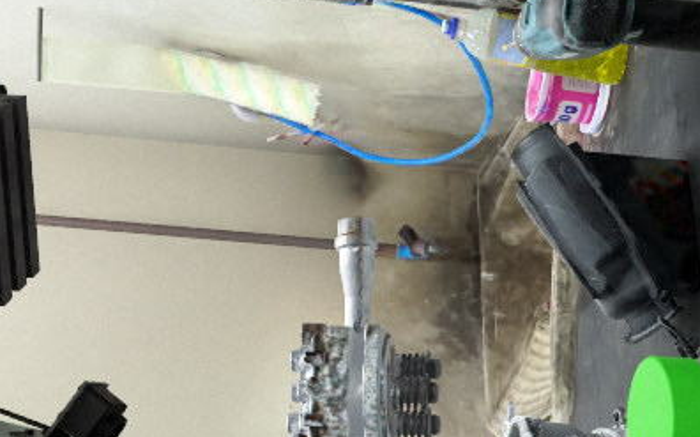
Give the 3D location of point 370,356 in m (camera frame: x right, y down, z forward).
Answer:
(0.009, 0.064, 0.421)

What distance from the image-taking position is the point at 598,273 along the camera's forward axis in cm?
76.6

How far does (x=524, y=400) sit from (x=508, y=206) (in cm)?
39.7

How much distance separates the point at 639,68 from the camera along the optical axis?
3.217 feet

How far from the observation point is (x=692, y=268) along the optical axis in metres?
0.775

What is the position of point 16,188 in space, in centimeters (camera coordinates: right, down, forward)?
(-3.8, -0.3, 10.3)

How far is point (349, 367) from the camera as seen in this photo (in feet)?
1.389

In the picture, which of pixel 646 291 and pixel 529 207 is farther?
pixel 529 207

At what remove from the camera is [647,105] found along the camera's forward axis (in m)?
0.943

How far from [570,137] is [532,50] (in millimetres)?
586

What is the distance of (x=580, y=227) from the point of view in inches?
30.04

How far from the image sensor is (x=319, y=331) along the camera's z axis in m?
0.427

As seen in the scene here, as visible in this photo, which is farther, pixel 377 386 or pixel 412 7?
pixel 412 7

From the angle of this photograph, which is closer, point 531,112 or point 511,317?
point 531,112

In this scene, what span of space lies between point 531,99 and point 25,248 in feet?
3.593

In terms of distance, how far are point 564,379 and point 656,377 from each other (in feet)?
2.848

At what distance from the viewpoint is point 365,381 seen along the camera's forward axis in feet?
1.362
